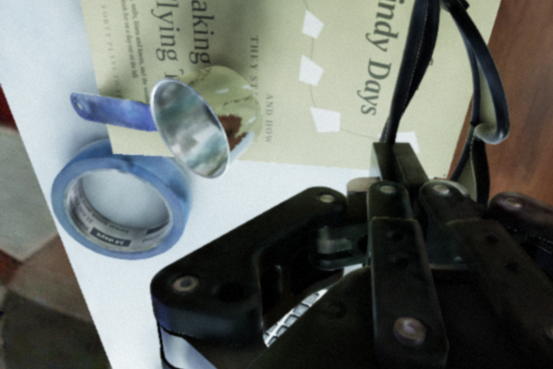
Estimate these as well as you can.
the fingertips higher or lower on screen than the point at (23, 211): higher
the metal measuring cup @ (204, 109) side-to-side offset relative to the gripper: left: 0.094 m
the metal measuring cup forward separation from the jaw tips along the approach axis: 0.076 m
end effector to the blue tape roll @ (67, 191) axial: 0.095 m
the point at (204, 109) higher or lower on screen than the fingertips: higher
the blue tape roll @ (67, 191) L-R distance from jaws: left: 0.200 m
